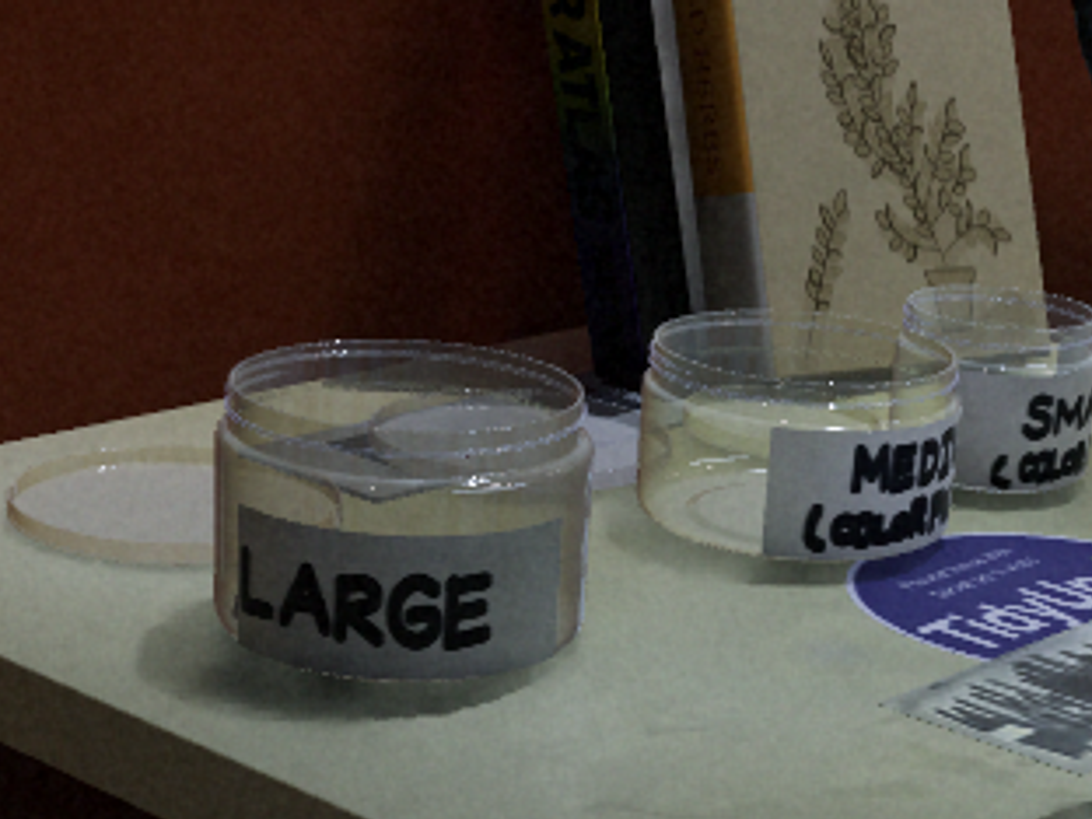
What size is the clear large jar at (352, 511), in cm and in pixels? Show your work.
Actual span ≈ 9.9 cm
Edge pixels: (213, 511), (590, 511)
Span in pixels = 590 − 213 = 377 px
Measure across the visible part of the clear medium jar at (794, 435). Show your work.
Actual span ≈ 9.9 cm
Edge pixels: (640, 435), (959, 435)
Span in pixels = 959 − 640 = 319 px
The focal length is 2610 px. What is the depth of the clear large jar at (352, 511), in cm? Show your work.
Distance = focal length × actual span ÷ span in pixels = 2610 × 9.9 ÷ 377 = 68.5 cm
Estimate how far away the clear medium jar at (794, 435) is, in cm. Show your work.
Distance = focal length × actual span ÷ span in pixels = 2610 × 9.9 ÷ 319 = 81.0 cm
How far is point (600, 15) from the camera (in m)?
0.941
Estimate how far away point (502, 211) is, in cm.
102.0
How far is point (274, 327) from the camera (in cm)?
94.1
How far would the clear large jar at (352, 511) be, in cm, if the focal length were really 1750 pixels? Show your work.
Distance = focal length × actual span ÷ span in pixels = 1750 × 9.9 ÷ 377 = 46.0 cm
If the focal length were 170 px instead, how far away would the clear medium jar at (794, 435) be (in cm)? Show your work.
Distance = focal length × actual span ÷ span in pixels = 170 × 9.9 ÷ 319 = 5.3 cm
